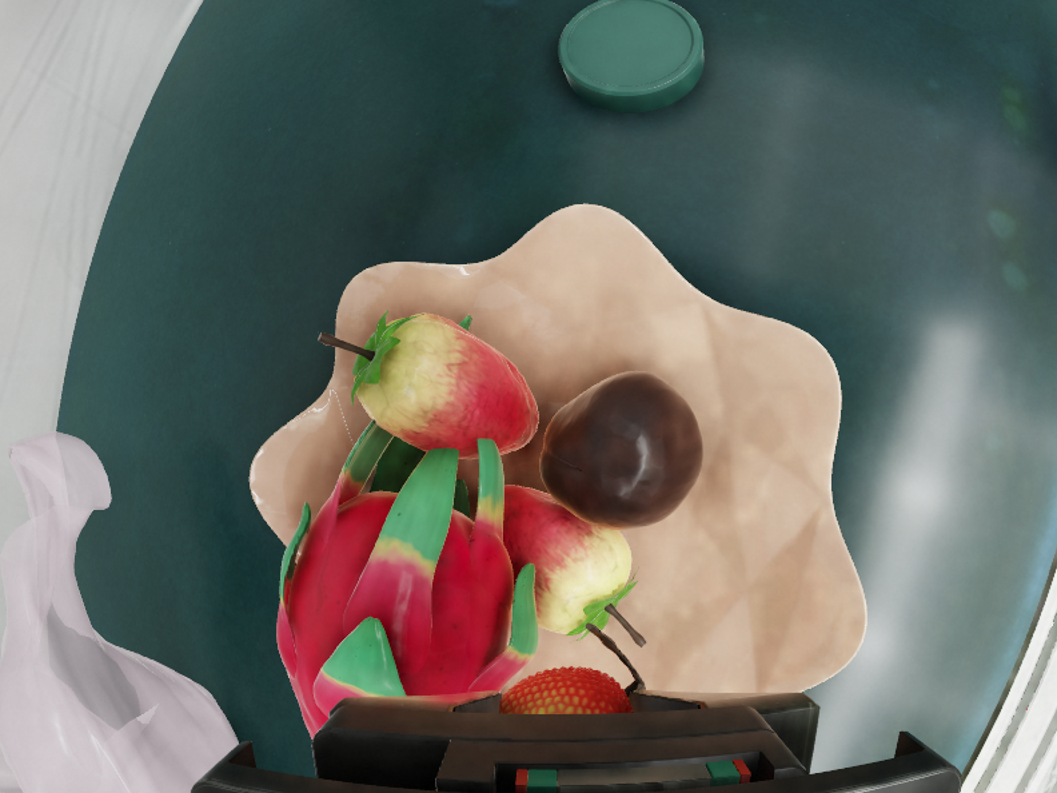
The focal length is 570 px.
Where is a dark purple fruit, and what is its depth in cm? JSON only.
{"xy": [643, 437], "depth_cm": 18.5}
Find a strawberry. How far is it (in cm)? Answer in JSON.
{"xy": [457, 399], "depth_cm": 19.7}
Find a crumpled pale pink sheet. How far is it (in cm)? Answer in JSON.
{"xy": [86, 744], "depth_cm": 20.3}
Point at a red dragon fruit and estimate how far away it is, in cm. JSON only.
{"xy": [419, 590], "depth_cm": 17.7}
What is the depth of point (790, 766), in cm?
6.1
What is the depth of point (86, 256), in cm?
38.3
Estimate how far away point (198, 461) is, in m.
0.329
